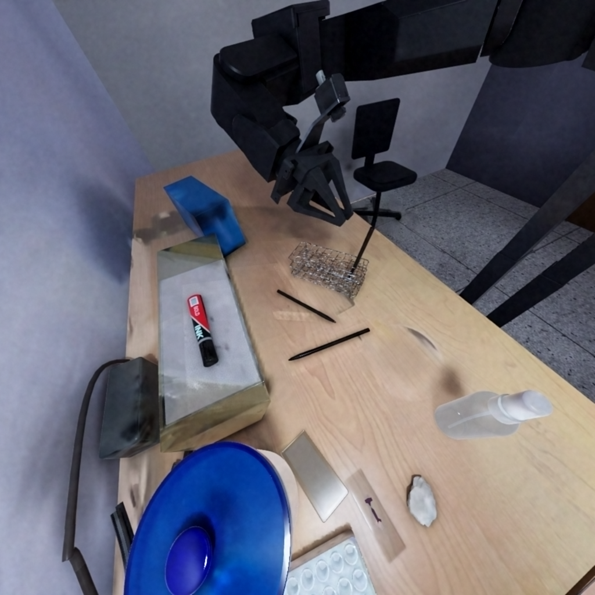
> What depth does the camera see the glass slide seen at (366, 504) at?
24.4 cm from the camera.
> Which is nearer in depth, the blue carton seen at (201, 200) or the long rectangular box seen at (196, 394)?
The long rectangular box is nearer.
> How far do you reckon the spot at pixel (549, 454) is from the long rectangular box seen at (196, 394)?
44.9 cm or so.
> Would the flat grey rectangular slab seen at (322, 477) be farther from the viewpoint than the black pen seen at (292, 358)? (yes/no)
No.
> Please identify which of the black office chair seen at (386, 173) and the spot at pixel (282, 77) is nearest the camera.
The spot at pixel (282, 77), by the look of it.
